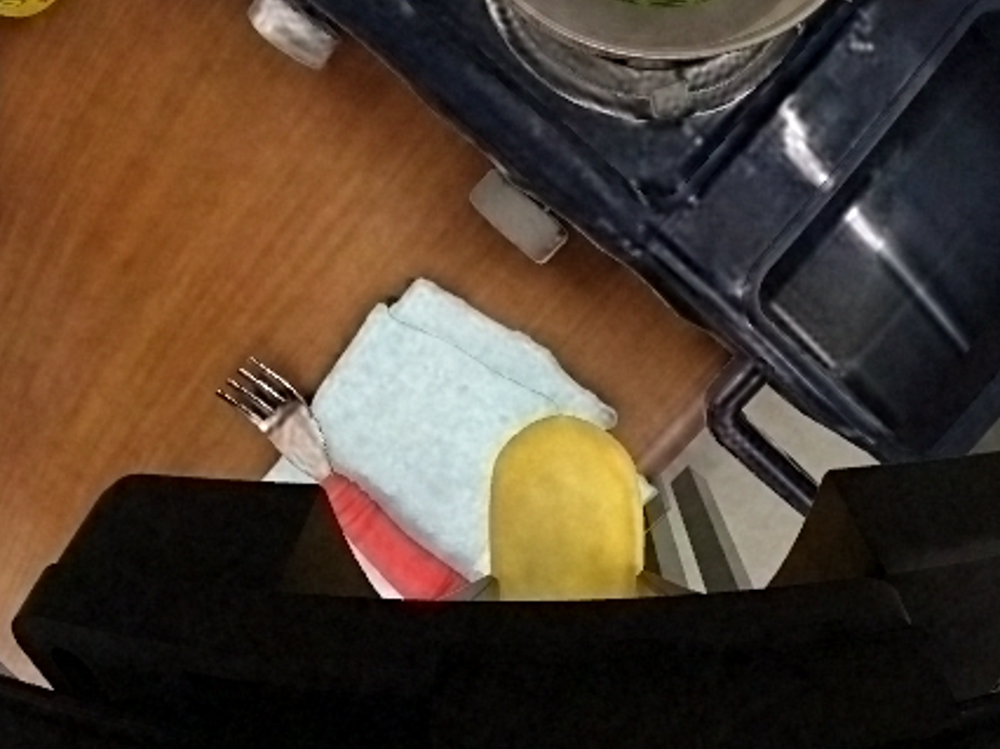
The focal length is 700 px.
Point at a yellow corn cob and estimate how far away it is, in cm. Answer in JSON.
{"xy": [559, 480], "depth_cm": 13.1}
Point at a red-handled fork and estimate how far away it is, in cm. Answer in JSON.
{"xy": [390, 562], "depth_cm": 22.7}
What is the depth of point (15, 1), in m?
0.187
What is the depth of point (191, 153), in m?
0.219
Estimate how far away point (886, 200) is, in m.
0.202
